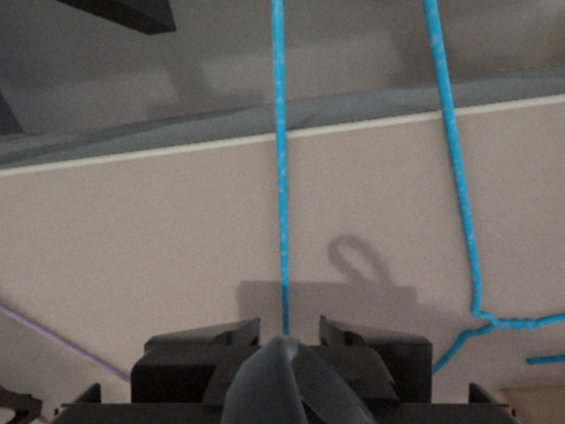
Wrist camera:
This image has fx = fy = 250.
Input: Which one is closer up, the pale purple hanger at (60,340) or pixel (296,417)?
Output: pixel (296,417)
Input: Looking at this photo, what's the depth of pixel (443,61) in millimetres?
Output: 89 mm
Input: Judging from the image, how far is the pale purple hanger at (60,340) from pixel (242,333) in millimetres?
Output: 151 mm
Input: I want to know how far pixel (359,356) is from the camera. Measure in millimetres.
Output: 68 mm
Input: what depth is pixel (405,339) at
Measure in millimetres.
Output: 75 mm
